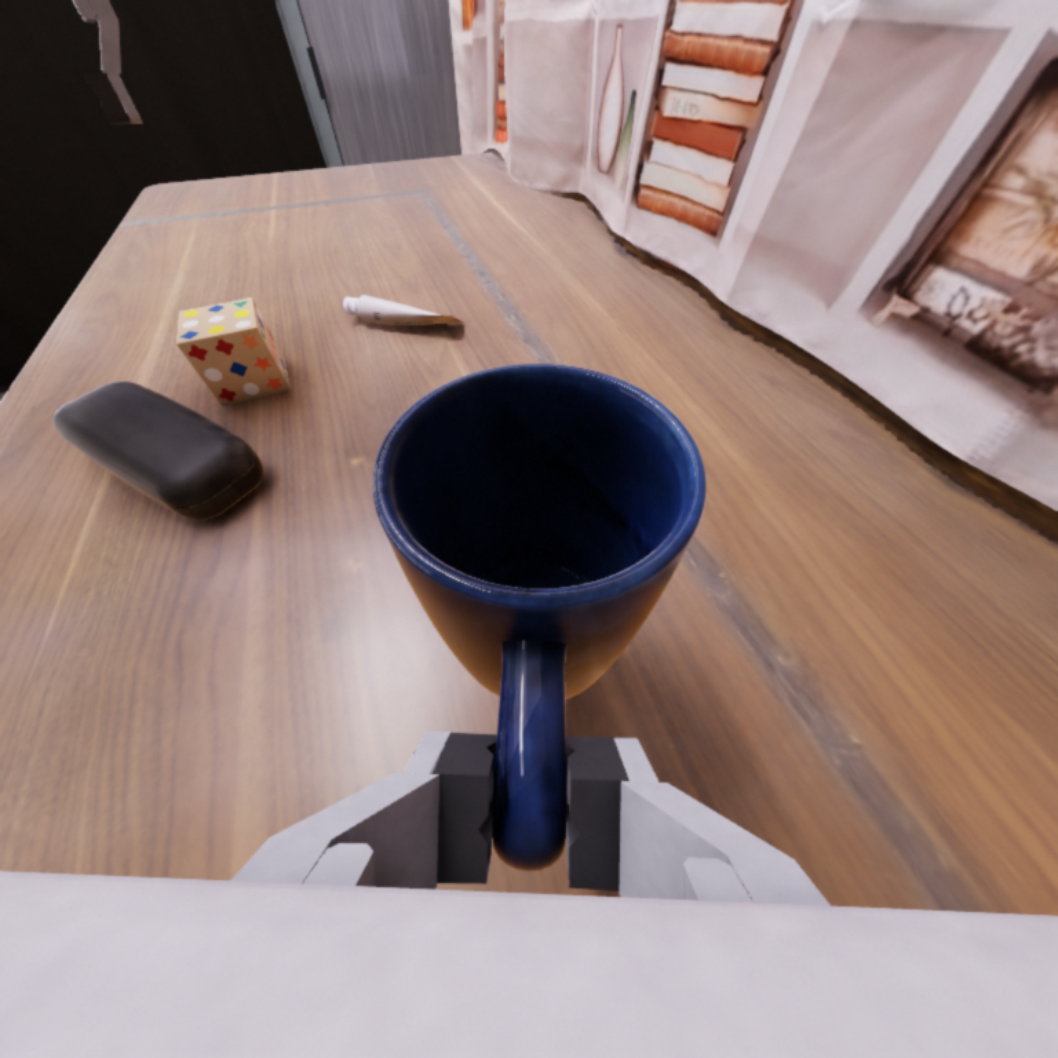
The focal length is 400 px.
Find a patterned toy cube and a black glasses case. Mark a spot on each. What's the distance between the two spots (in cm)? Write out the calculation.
Patterned toy cube: pixel (232, 374), depth ≈ 33.1 cm
Black glasses case: pixel (186, 451), depth ≈ 25.8 cm
Difference in the image plane ≈ 8.1 cm
Depth difference = 33.1 - 25.8 = 7.3 cm
Distance = sqrt(difference in the image plane^2 + depth difference^2) = sqrt(8.1^2 + 7.3^2) = 10.9 cm
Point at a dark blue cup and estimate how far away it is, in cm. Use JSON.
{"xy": [554, 474], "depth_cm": 15.5}
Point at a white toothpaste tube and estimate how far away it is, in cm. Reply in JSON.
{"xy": [383, 314], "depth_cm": 40.8}
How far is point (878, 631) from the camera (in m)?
0.224
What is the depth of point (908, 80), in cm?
25.9
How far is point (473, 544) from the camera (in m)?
0.170
